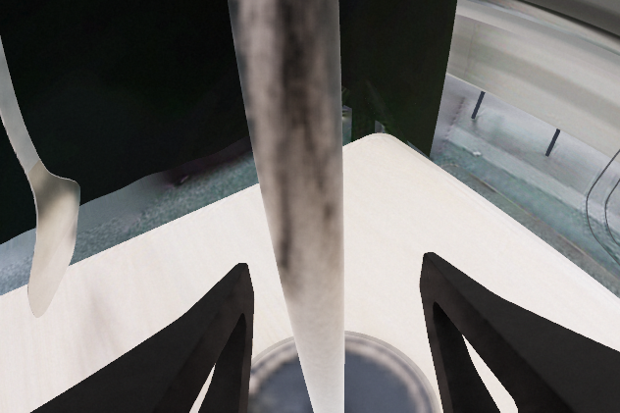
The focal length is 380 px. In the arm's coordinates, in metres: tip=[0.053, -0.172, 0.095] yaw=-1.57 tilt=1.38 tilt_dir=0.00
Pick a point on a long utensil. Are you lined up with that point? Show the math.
Long utensil: pixel (62, 229)
Spot straight below the gripper: (338, 407)
Error right in the image ≈ -0.173 m
Error up in the image ≈ 0.075 m
Image right, in the arm's axes = (cos(yaw), sin(yaw)) = (cos(-1.57), sin(-1.57)) = (0.001, -1.000)
Image up, in the arm's axes = (-sin(yaw), cos(yaw)) = (1.000, 0.001)
Move = error right × image right + error up × image up = -0.173 × (0.001, -1.000) + 0.075 × (1.000, 0.001) = (0.075, 0.173) m
Goal = tip + move = (0.053, -0.172) + (0.075, 0.173) = (0.128, 0.001) m
Distance to move = √(0.075² + 0.173²) = 0.189 m
Lined up (within 0.02 m)? 0.189 ≥ 0.02, so no
